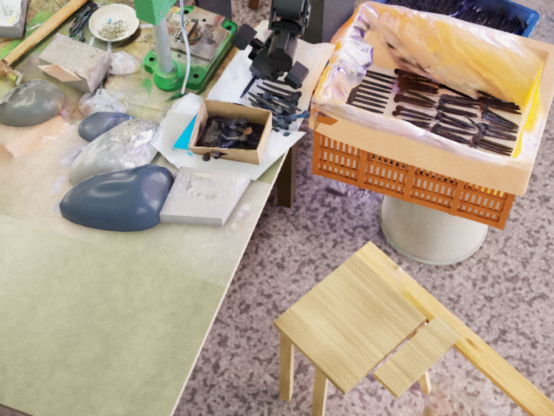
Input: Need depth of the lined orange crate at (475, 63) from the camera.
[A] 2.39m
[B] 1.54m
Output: A
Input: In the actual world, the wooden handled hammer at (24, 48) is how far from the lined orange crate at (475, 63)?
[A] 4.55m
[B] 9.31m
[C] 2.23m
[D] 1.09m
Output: D
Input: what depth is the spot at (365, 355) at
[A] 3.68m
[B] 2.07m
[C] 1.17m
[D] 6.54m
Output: B
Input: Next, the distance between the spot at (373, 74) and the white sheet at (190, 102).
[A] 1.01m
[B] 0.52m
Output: B
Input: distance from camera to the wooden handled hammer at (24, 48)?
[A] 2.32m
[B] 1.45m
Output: A
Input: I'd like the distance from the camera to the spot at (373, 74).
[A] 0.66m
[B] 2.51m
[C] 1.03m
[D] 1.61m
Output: B
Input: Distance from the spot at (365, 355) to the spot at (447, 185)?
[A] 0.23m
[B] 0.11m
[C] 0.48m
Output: C
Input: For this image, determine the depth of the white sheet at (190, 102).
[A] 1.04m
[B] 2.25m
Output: B
